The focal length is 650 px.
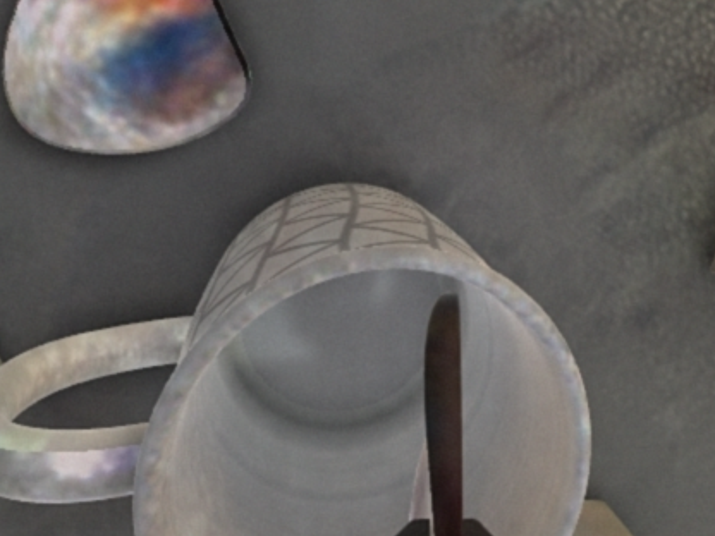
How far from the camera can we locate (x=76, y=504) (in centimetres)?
21.7

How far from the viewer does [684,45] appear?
19.9 cm

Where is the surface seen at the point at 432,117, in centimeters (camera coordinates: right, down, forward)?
(2.4, -4.8, 19.7)

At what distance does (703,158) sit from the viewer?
21.0 centimetres

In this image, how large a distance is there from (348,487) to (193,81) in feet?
0.381

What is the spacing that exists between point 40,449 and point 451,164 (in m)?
0.126

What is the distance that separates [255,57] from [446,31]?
58 millimetres

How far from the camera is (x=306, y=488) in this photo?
0.184m

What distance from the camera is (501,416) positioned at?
0.541 ft

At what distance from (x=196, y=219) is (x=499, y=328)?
0.305 ft

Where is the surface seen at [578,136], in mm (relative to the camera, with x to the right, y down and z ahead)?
(74, -44, 203)

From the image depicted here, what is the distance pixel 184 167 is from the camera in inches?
7.65

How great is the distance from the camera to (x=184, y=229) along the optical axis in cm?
19.9

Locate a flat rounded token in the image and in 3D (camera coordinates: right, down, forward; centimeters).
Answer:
[97, 47], at (-6.7, -6.0, 17.3)

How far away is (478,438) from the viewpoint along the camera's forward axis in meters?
0.172
